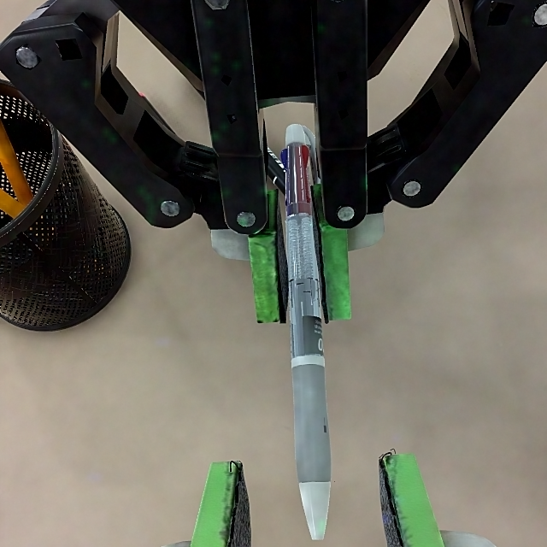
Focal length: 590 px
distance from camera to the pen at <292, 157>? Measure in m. ~0.217 m
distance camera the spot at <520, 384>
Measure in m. ~0.281 m
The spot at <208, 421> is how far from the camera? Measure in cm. ~28.6 cm
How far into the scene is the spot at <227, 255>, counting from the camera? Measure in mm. ~178 mm
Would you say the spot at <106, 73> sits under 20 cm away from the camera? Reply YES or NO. YES
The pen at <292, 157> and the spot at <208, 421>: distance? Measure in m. ~0.138 m
